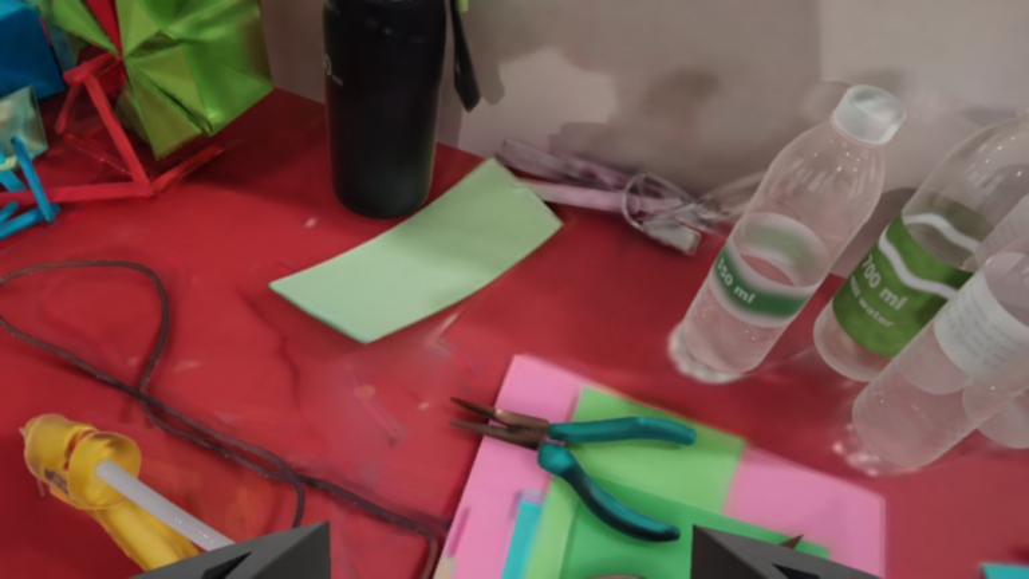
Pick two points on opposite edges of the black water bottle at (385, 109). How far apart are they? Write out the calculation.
Physical size ≈ 7.8 cm
Opposite edges: (325, 109), (439, 109)
Apparent size = 439 − 325 = 114 px
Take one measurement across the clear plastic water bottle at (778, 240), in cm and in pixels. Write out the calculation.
Physical size ≈ 6.0 cm
Opposite edges: (741, 219), (829, 270)
Apparent size = √((829 − 741)² + (270 − 219)²) = 102 px
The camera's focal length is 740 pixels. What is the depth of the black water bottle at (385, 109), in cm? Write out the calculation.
Distance from the camera = focal length × physical size / apparent size = 740 × 7.8 / 114 = 50.6 cm
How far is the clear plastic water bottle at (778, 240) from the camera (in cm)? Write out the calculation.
Distance from the camera = focal length × physical size / apparent size = 740 × 6.0 / 102 = 43.5 cm
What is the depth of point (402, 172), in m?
0.534
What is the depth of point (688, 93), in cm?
51.6
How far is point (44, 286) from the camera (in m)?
0.486
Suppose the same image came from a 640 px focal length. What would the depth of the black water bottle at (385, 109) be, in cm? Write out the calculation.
Distance from the camera = focal length × physical size / apparent size = 640 × 7.8 / 114 = 43.8 cm
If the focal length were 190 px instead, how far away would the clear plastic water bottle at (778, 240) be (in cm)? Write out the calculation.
Distance from the camera = focal length × physical size / apparent size = 190 × 6.0 / 102 = 11.2 cm
